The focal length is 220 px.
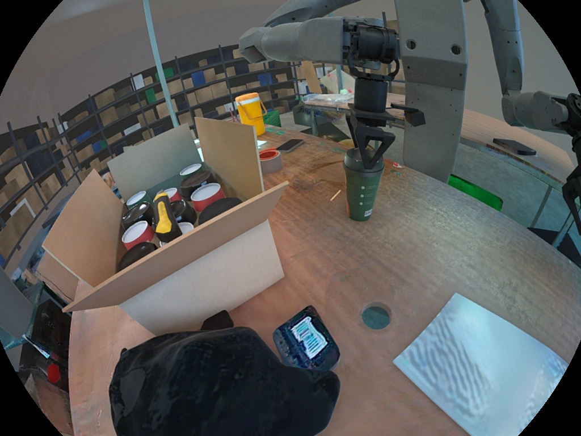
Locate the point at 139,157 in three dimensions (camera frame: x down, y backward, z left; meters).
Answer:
(-0.150, -0.435, 0.376)

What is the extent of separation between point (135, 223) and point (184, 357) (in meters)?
0.27

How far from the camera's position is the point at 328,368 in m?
0.20

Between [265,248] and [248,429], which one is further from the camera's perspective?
[265,248]

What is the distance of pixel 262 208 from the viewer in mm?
215

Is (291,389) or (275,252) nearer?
(291,389)

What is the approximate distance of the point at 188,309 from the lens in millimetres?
280

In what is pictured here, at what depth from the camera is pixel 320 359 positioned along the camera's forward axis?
0.695ft

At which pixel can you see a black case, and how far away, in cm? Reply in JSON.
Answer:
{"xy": [521, 149], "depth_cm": 64.8}

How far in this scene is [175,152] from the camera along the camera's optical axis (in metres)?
0.48

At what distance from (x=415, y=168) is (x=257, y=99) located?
83.0 cm

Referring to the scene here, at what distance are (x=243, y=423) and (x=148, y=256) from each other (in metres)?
0.17

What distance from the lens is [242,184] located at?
1.082 feet

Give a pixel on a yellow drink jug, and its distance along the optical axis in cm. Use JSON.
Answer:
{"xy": [253, 112], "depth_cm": 102.2}

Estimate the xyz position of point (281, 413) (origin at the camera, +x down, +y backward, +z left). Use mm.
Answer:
(190, -151, 9)

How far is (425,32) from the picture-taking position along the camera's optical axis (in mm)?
320

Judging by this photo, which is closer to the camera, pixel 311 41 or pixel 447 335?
pixel 447 335

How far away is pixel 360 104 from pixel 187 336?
42.9 cm

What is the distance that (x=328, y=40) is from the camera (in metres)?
0.28
